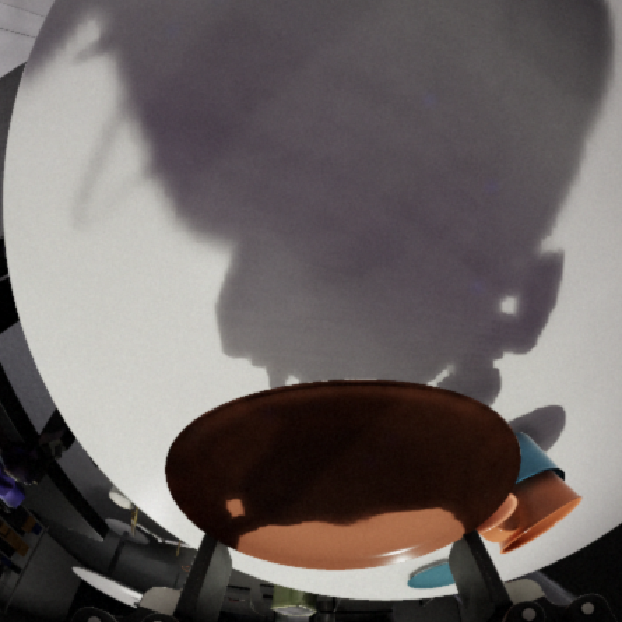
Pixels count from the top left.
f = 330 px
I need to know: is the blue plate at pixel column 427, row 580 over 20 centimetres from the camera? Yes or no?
yes
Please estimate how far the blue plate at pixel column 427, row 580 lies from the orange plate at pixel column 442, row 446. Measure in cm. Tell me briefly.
roughly 38.7 centimetres
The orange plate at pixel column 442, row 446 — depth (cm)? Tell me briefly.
7.2 centimetres or so.
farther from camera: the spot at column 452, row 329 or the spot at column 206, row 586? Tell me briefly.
Looks like the spot at column 452, row 329.
